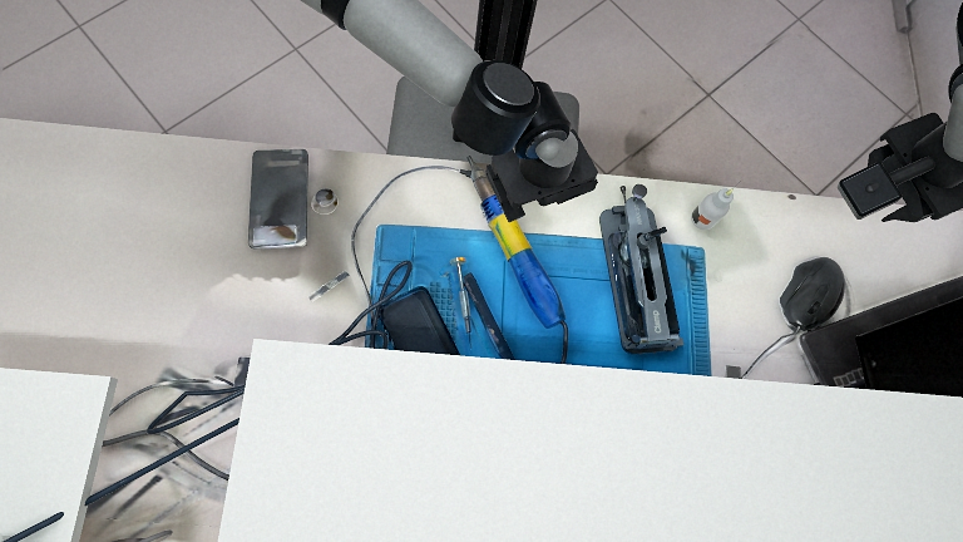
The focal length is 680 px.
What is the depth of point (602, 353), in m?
0.887
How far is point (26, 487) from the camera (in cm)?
57.6
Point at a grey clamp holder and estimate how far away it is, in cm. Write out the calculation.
Position in the image: (645, 254)
Edge pixels: (609, 275), (660, 266)
Apparent span = sqrt((660 - 609)^2 + (275 - 266)^2) = 52 px
Actual span ≈ 6.9 cm
Depth = focal length * actual span / apparent span = 680 * 6.9 / 52 = 90.2 cm
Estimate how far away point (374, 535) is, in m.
0.586
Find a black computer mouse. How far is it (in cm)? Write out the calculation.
Position in the image: (815, 281)
Edge pixels: (796, 327), (831, 259)
Apparent span = sqrt((831 - 796)^2 + (327 - 259)^2) = 76 px
Actual span ≈ 10.7 cm
Depth = focal length * actual span / apparent span = 680 * 10.7 / 76 = 95.7 cm
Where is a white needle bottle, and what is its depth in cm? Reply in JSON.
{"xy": [709, 218], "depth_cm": 92.0}
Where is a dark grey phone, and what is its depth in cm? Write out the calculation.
Position in the image: (285, 200)
Edge pixels: (251, 198), (307, 200)
Apparent span = sqrt((307 - 251)^2 + (200 - 198)^2) = 56 px
Actual span ≈ 7.4 cm
Depth = focal length * actual span / apparent span = 680 * 7.4 / 56 = 89.9 cm
